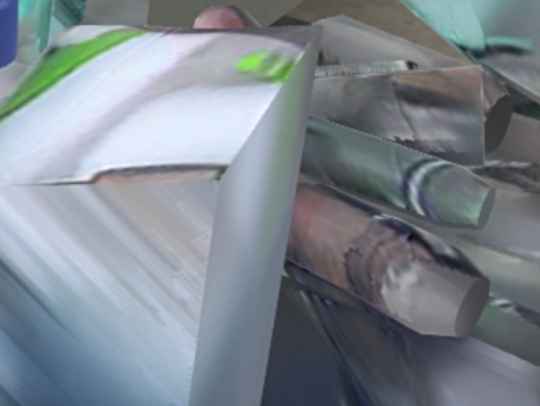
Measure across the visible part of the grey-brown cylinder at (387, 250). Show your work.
Real size ≈ 3.5 cm
Edge pixels: (364, 299), (403, 220)
Size in pixels = √((403 − 364)² + (299 − 220)²) = 88 px
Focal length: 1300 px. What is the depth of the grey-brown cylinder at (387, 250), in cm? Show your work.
Depth = focal length × real size / size in pixels = 1300 × 3.5 / 88 = 51.7 cm
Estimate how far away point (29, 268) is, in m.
0.338
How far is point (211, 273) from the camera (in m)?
0.342
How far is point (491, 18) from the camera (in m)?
0.665
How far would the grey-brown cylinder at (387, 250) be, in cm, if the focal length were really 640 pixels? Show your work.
Depth = focal length × real size / size in pixels = 640 × 3.5 / 88 = 25.5 cm
